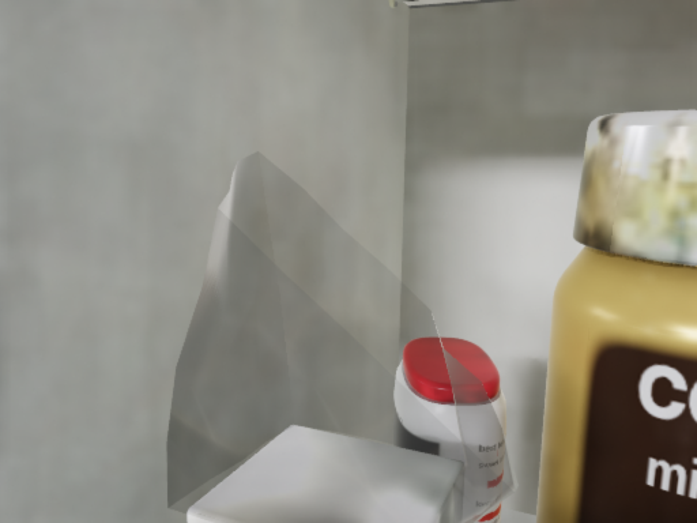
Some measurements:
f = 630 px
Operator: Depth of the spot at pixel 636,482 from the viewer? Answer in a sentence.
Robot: From the lens, the spot at pixel 636,482 is about 0.149 meters away.
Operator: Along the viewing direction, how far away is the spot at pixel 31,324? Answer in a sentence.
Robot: The spot at pixel 31,324 lies at roughly 0.121 meters from the camera.
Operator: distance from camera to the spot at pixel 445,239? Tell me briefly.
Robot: The depth of the spot at pixel 445,239 is 0.307 meters.
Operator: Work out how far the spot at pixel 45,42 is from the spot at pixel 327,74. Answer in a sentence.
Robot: The spot at pixel 327,74 lies at a distance from the spot at pixel 45,42 of about 0.121 meters.
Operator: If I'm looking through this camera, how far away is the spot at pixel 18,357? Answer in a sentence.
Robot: The camera is separated from the spot at pixel 18,357 by 0.119 meters.
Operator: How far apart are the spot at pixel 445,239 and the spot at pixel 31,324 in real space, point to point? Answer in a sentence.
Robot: The vector from the spot at pixel 445,239 to the spot at pixel 31,324 has a length of 0.217 meters.
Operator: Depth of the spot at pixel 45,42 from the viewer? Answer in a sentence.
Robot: The spot at pixel 45,42 appears at a camera distance of 0.118 meters.
